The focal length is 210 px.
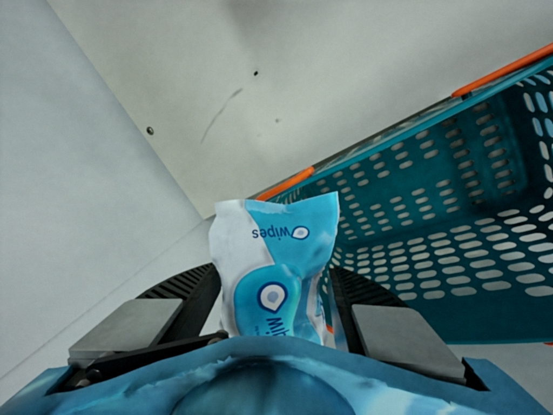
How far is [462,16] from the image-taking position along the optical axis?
0.176m

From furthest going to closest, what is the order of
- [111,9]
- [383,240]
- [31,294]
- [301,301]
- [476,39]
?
[383,240], [111,9], [31,294], [476,39], [301,301]

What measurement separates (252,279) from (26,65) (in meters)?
0.391

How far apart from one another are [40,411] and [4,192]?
26.4cm

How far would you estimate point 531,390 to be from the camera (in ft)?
0.742

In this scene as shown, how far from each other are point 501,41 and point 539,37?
23mm

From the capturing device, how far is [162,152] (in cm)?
35.8

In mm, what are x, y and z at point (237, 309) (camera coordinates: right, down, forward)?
(-24, 62, 128)

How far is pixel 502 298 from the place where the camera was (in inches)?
9.91

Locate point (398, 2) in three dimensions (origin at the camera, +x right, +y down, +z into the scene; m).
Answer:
(0.106, -0.178, 0.186)

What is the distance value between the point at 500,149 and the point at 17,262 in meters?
0.608

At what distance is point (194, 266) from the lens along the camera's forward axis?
13.88 inches

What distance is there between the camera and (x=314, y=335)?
0.154 metres

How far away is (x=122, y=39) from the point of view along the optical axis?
0.292 metres

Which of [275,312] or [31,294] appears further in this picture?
[31,294]

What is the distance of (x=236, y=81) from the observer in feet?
0.867

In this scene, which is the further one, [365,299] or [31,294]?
[31,294]
